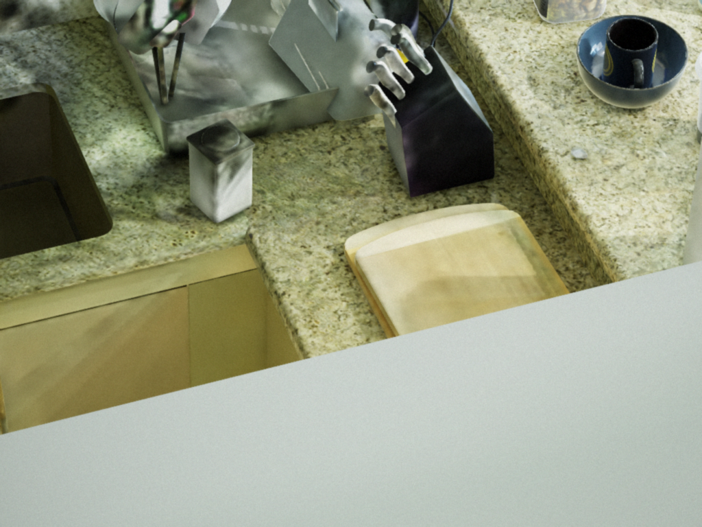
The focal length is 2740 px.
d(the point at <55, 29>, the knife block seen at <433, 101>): 0.79 meters
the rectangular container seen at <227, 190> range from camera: 4.38 meters
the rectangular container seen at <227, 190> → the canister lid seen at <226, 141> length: 0.08 meters
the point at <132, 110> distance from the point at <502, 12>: 0.65 meters
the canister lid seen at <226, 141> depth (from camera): 4.35 meters
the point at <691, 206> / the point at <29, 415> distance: 1.18 meters
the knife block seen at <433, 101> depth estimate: 4.33 meters
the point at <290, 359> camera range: 4.46 meters
